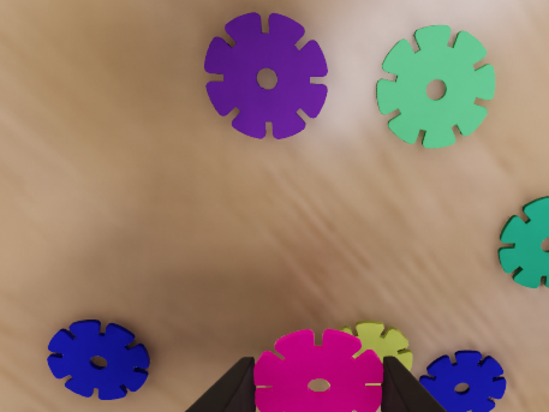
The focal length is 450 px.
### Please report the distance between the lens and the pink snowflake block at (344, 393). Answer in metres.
~0.109m.

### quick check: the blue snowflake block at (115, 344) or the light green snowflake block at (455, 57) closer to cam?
The light green snowflake block.

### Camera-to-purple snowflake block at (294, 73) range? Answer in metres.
~0.122m.

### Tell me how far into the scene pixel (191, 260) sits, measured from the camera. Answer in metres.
~0.150m.

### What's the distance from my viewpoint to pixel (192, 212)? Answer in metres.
~0.143m.

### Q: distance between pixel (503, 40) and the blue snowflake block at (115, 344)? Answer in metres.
~0.153m.

